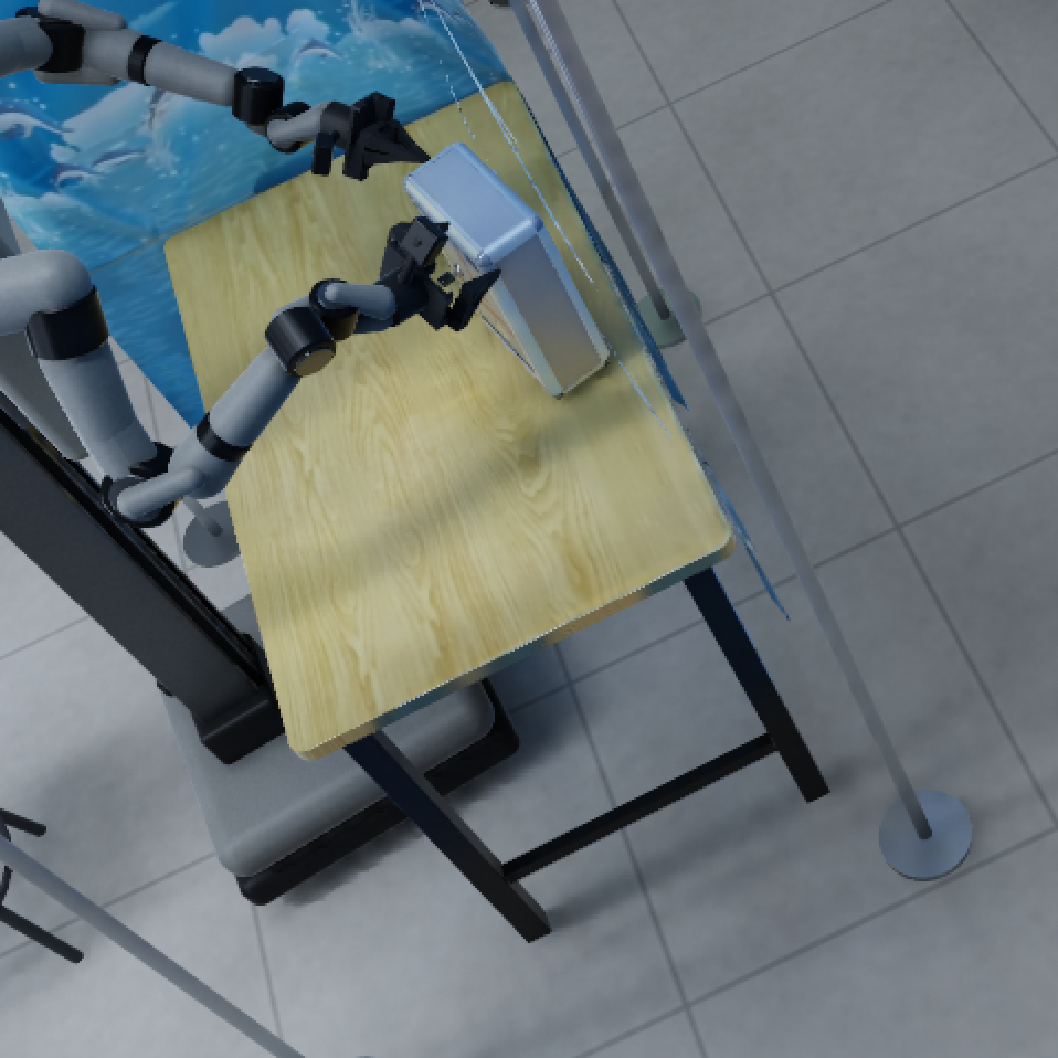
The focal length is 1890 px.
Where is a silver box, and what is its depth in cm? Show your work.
Position in the image: (553, 319)
Opposite edges: (441, 151), (579, 384)
Size in the image = sqrt((579 - 441)^2 + (384 - 151)^2) = 271 px
Physical size ≈ 34.7 cm
Distance = focal length * physical size / size in the image = 1890 * 34.7 / 271 = 242.0 cm
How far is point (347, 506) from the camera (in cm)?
248.7
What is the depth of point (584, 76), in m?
1.590
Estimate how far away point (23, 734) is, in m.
3.371
